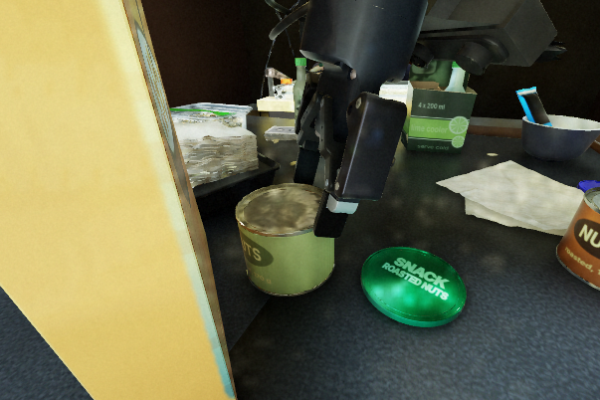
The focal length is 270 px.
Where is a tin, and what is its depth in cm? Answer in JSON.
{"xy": [279, 252], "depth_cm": 20.1}
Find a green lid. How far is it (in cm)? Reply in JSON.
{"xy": [430, 298], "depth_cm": 21.4}
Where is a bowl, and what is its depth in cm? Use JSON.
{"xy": [560, 144], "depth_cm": 44.3}
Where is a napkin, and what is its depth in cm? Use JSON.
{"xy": [537, 209], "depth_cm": 32.5}
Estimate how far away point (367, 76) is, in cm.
16.2
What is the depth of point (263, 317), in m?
0.207
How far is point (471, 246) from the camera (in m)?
0.280
